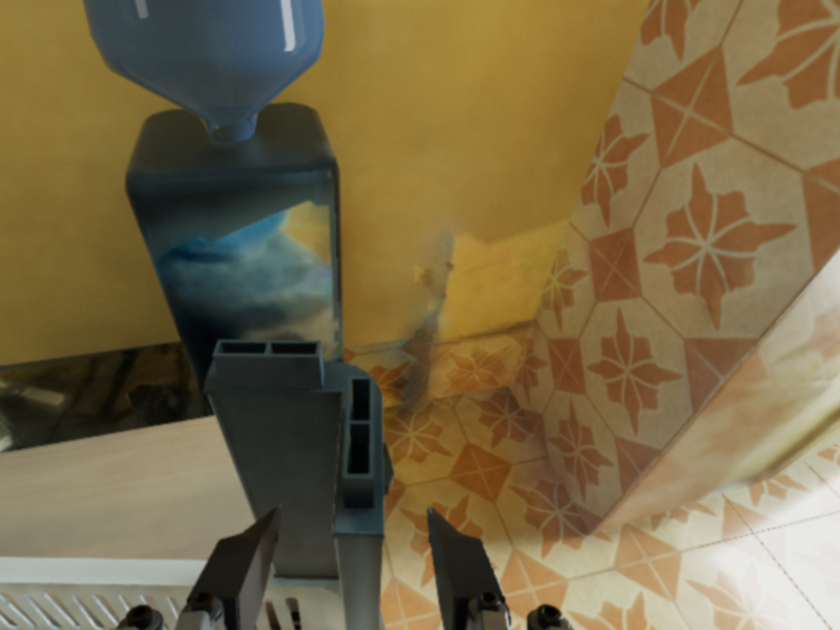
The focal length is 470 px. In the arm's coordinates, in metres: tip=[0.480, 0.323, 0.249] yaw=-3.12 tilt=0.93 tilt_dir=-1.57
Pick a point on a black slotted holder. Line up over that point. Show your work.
Black slotted holder: pixel (312, 470)
Going straight down, the gripper lands at: (353, 625)
Error right in the picture ≈ -0.020 m
Error up in the picture ≈ 0.032 m
Picture right, in the arm's axes = (cos(yaw), sin(yaw)) = (cos(-3.12), sin(-3.12)) = (-1.000, -0.022)
Picture up, in the arm's axes = (-sin(yaw), cos(yaw)) = (0.022, -1.000)
Move = error right · picture right + error up · picture up = -0.020 · (-1.000, -0.022) + 0.032 · (0.022, -1.000) = (0.021, -0.032) m
Target = tip + move = (0.480, 0.323) + (0.021, -0.032) = (0.501, 0.291) m
Distance to move = √(0.021² + (-0.032)²) = 0.038 m
Already lined up (within 0.02 m)? 0.038 ≥ 0.02, so no
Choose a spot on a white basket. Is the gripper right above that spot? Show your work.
White basket: pixel (0, 573)
Going straight down, the gripper lands at: (353, 625)
Error right in the picture ≈ -0.240 m
Error up in the picture ≈ 0.033 m
Picture right, in the arm's axes = (cos(yaw), sin(yaw)) = (cos(-3.12), sin(-3.12)) = (-1.000, -0.022)
Picture up, in the arm's axes = (-sin(yaw), cos(yaw)) = (0.022, -1.000)
Move = error right · picture right + error up · picture up = -0.240 · (-1.000, -0.022) + 0.033 · (0.022, -1.000) = (0.241, -0.028) m
Target = tip + move = (0.480, 0.323) + (0.241, -0.028) = (0.721, 0.295) m
Distance to move = √(0.241² + (-0.028)²) = 0.243 m
Lined up (within 0.02 m)? 0.243 ≥ 0.02, so no
